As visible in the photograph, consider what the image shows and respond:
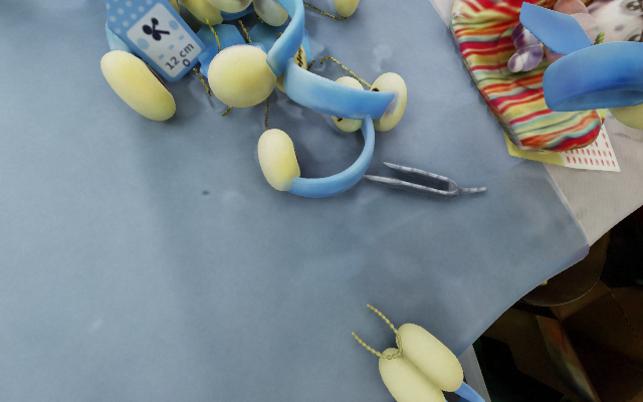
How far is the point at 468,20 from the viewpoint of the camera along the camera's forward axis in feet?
0.781

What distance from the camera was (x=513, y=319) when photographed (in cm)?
72.2

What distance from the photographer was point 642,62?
91mm

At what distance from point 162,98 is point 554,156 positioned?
383 mm

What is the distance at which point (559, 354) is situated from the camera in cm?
56.8

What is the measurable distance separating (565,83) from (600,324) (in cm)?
110.0

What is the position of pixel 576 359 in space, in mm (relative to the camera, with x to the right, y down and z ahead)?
(705, 438, 572)

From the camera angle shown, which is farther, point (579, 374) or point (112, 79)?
point (579, 374)

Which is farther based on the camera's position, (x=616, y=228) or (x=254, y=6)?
(x=616, y=228)

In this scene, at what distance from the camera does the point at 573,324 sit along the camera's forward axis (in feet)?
2.471

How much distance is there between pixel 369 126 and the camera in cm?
15.7

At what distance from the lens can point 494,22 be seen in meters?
0.237

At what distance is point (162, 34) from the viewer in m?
0.156

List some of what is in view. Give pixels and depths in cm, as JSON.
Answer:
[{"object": "yellow blue accessory", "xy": [608, 67], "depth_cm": 9.1}]

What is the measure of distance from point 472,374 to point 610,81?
0.735m

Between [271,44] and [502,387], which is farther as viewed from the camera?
[502,387]

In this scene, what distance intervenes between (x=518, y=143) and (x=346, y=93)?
8.06 inches

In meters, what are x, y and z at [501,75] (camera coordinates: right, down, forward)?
(0.212, -0.147, 0.243)
